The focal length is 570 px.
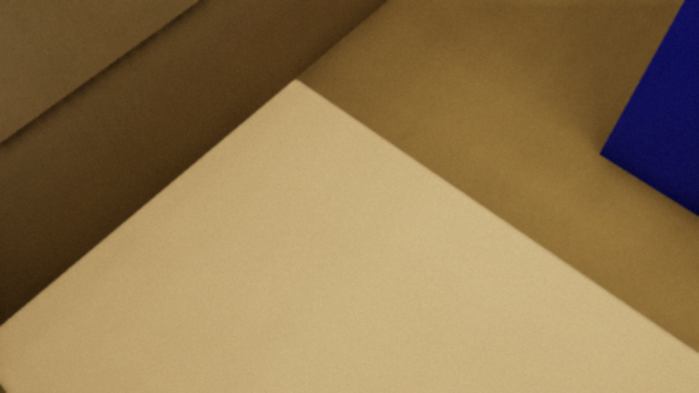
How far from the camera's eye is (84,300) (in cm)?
21.6

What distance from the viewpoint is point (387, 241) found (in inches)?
8.71

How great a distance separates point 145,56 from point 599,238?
238 millimetres

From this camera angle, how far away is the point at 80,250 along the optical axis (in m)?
0.301

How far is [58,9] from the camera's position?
0.697 ft

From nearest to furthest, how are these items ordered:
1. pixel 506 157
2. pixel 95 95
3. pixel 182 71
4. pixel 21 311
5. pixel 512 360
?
1. pixel 512 360
2. pixel 21 311
3. pixel 95 95
4. pixel 182 71
5. pixel 506 157

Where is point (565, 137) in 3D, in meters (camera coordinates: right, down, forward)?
(0.123, -0.034, 0.325)

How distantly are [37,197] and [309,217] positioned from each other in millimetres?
130

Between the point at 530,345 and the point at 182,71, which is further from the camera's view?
the point at 182,71

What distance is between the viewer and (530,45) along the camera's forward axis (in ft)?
1.186

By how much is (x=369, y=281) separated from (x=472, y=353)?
0.044 m

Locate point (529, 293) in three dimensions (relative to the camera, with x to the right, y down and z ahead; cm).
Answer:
(6.5, 3.5, 20.7)

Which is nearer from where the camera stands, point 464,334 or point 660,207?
point 464,334

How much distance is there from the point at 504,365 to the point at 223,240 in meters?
0.114

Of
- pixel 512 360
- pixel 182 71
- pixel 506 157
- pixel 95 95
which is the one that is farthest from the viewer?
pixel 506 157

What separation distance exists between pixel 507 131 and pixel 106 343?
0.770 feet

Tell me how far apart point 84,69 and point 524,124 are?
231 millimetres

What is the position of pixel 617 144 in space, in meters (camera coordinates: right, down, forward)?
(0.142, -0.027, 0.302)

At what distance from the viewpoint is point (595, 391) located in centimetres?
18.9

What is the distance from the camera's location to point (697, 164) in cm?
27.3

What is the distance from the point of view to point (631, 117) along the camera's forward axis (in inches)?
11.14

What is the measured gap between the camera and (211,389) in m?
0.197

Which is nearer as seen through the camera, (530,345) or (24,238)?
(530,345)
